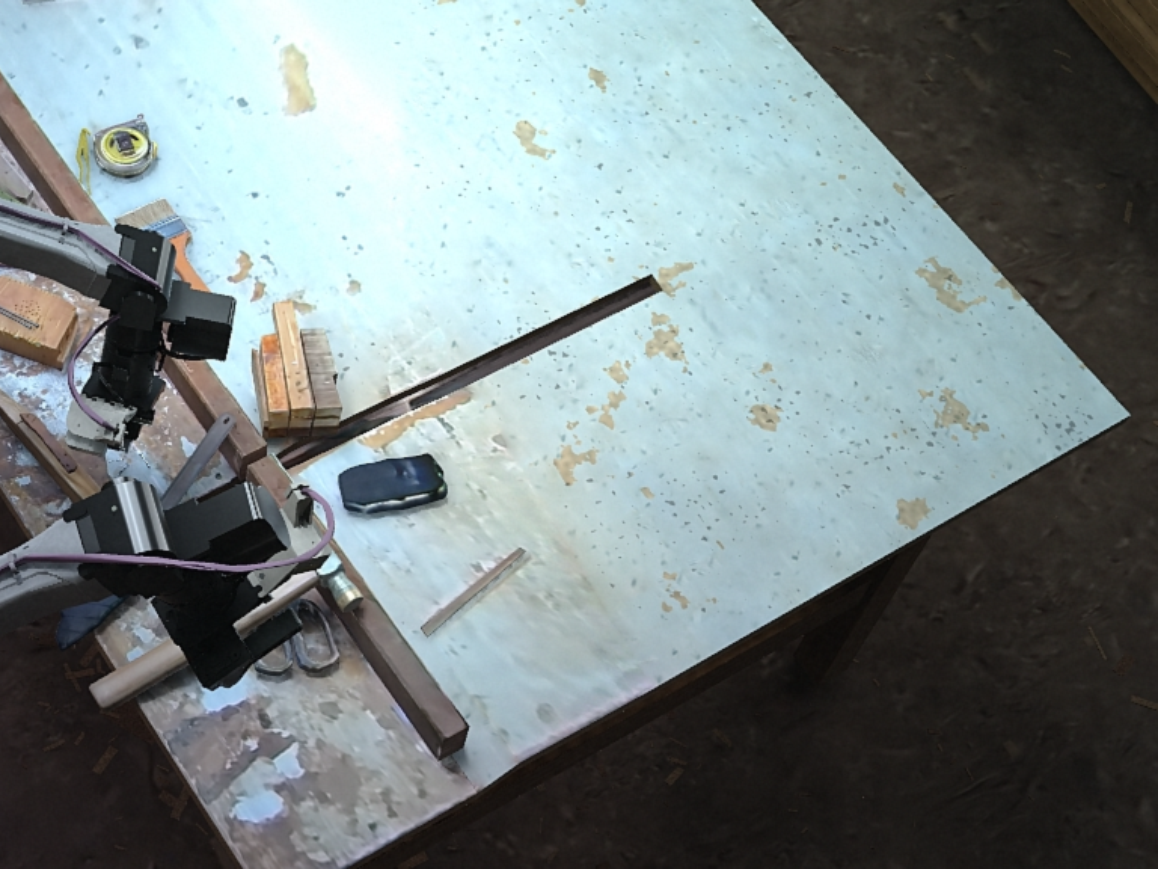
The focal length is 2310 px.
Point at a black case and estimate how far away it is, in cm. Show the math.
Position in the image: (365, 489)
Opposite edges: (340, 492), (443, 477)
Size in pixels = sqrt((443 - 340)**2 + (492 - 477)**2) = 104 px
True size ~ 11.7 cm
Depth = focal length * true size / size in pixels = 2310 * 11.7 / 104 = 259.9 cm
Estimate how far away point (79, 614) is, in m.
2.429
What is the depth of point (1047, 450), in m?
2.723
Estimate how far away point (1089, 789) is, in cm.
335.7
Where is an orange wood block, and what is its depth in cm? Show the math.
Position in the image: (58, 334)
Opposite edges: (14, 354), (37, 288)
Size in pixels = sqrt((37 - 14)**2 + (354 - 288)**2) = 70 px
True size ~ 8.0 cm
Depth = focal length * true size / size in pixels = 2310 * 8.0 / 70 = 264.0 cm
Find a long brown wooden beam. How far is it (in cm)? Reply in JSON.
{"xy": [39, 169], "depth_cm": 270.8}
